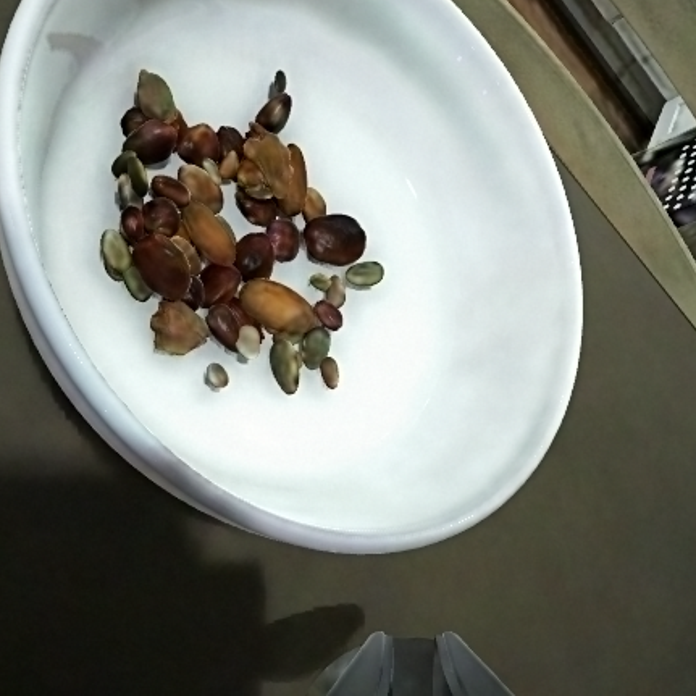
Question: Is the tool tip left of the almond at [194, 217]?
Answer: No.

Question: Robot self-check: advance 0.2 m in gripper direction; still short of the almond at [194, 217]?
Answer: No.

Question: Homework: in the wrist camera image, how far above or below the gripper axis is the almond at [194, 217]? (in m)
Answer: 0.009 m up.

